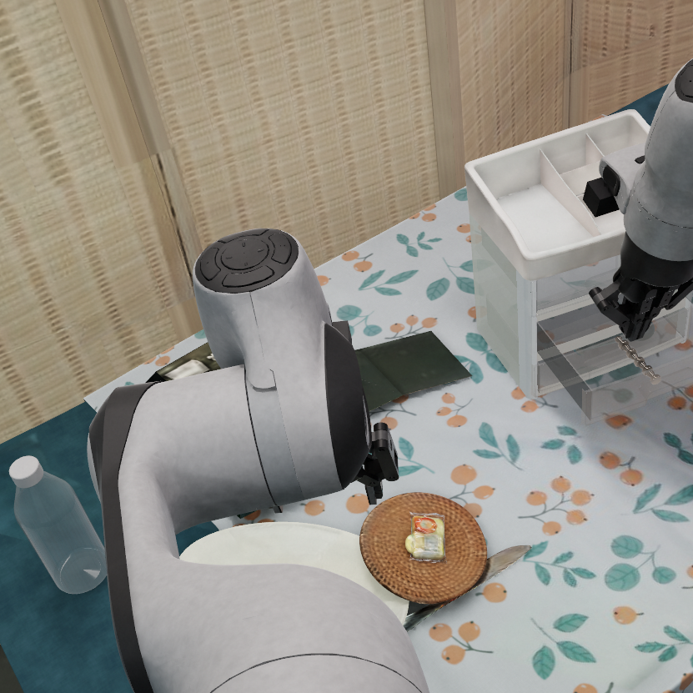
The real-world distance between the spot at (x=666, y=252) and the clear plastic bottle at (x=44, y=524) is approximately 25.7 inches.
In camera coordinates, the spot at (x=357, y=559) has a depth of 40.9 inches.
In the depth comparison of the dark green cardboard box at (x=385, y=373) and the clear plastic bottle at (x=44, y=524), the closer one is the clear plastic bottle.
